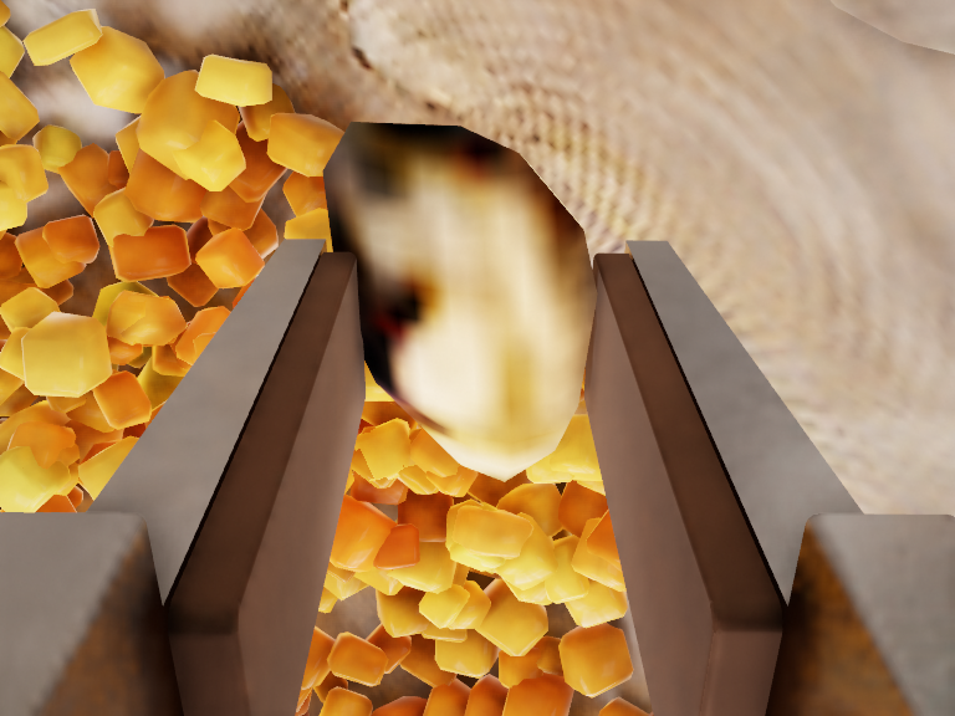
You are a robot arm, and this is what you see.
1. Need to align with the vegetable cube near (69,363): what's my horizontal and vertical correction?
0.058 m left and 0.024 m down
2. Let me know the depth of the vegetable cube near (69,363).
0.129 m
